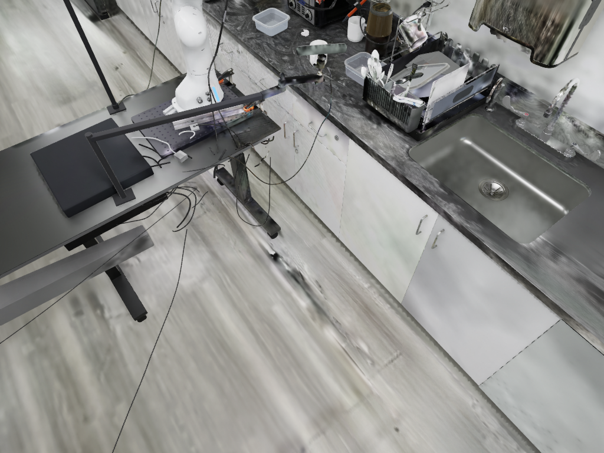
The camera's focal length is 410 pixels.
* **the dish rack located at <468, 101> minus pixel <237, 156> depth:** -44 cm
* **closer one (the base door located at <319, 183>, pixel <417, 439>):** pixel <417, 439>
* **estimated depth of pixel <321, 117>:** 177 cm
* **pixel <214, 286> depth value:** 221 cm
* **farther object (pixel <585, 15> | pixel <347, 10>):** pixel <347, 10>
